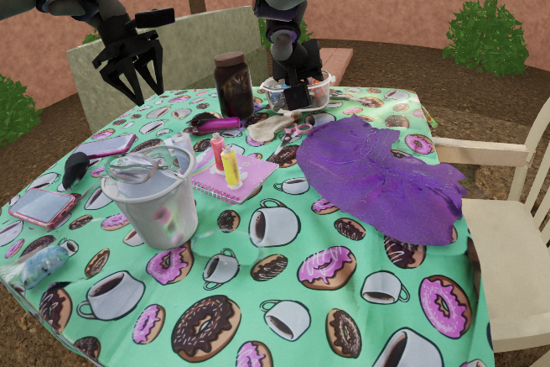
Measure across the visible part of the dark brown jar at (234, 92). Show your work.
Physical size ≈ 7.6 cm
Edge pixels: (217, 95), (252, 89)
Size in pixels = √((252 - 217)² + (95 - 89)²) = 36 px
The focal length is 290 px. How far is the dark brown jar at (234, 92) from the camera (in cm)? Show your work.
Distance = focal length · physical size / size in pixels = 290 · 7.6 / 36 = 61.2 cm
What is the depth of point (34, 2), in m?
0.281
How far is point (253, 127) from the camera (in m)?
0.575
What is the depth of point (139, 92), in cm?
40.1
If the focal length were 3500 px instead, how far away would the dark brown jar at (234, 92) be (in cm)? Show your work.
Distance = focal length · physical size / size in pixels = 3500 · 7.6 / 36 = 738.9 cm
